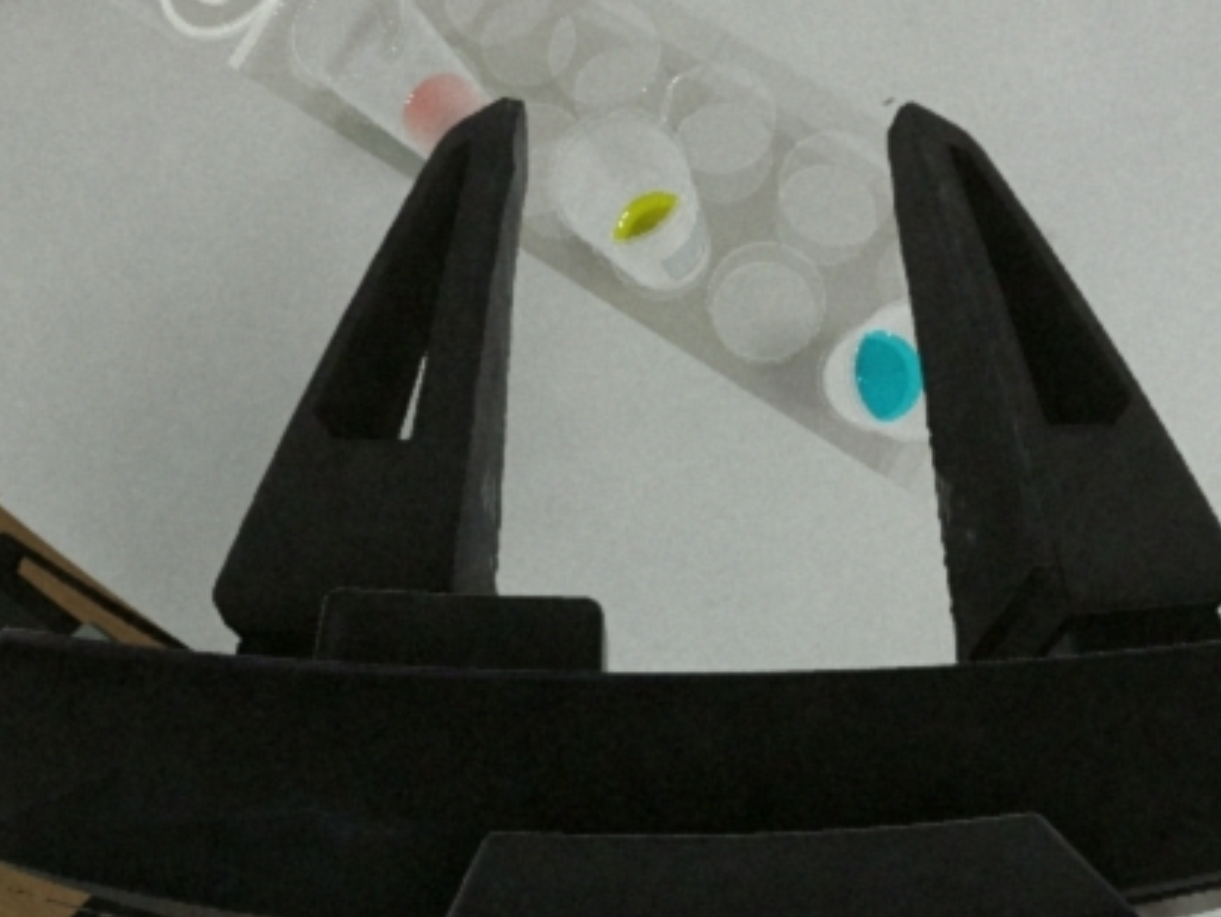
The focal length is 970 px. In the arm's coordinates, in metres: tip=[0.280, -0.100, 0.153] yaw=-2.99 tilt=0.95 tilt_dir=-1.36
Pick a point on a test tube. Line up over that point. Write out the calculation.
Test tube: at (603, 163)
Where the gripper would land: (735, 296)
Gap right in the picture ≈ -0.031 m
Gap up in the picture ≈ 0.024 m
Picture right, in the arm's axes = (cos(yaw), sin(yaw)) = (cos(-2.99), sin(-2.99)) = (-0.989, -0.151)
Picture up, in the arm's axes = (-sin(yaw), cos(yaw)) = (0.151, -0.989)
Move = gap right × picture right + gap up × picture up = -0.031 × (-0.989, -0.151) + 0.024 × (0.151, -0.989) = (0.034, -0.019) m
New position = tip + move = (0.280, -0.100) + (0.034, -0.019) = (0.314, -0.119) m
Length of the move = √(0.034² + (-0.019)²) = 0.039 m
Lined up before the move (within 0.02 m)? 0.039 ≥ 0.02, so no
